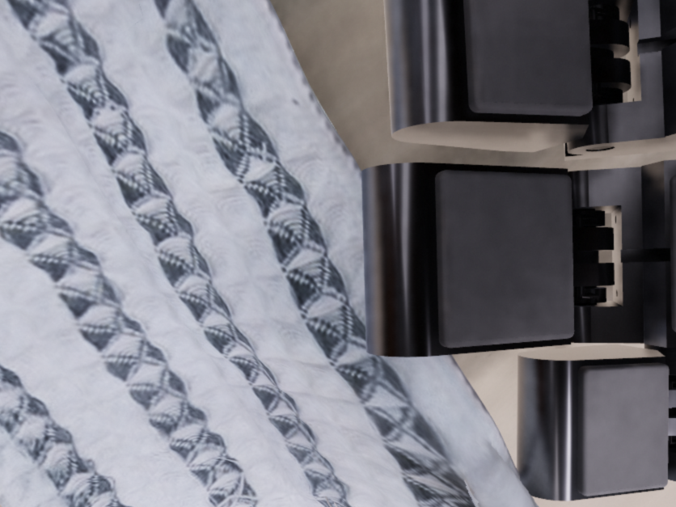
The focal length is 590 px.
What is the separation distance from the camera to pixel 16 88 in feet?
0.462

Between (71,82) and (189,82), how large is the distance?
0.033m

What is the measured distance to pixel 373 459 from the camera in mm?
141

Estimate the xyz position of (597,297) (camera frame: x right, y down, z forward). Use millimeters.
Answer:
(47, 8, 103)

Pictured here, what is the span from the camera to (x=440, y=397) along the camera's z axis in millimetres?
116

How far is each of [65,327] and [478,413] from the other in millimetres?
106

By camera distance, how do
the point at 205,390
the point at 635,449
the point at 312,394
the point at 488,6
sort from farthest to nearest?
the point at 205,390
the point at 312,394
the point at 635,449
the point at 488,6

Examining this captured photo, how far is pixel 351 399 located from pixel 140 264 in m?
0.064

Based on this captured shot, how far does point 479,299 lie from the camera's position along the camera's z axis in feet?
0.280

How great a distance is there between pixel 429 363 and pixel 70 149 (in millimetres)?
96

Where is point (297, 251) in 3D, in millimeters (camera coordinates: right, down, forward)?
(-8, 0, 125)

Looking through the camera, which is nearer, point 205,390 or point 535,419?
point 535,419

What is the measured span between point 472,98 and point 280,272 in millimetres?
61

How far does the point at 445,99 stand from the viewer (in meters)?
0.083

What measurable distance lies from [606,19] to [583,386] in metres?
0.068

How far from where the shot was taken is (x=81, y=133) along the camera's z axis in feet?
0.470

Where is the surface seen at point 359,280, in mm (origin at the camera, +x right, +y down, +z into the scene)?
(5, 6, 120)

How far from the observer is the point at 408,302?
8.6 cm

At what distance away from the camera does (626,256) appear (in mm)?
102

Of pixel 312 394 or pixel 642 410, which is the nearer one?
pixel 642 410

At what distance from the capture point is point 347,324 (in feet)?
0.404

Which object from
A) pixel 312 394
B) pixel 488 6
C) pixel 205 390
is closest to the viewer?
pixel 488 6

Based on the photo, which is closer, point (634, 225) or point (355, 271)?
point (634, 225)
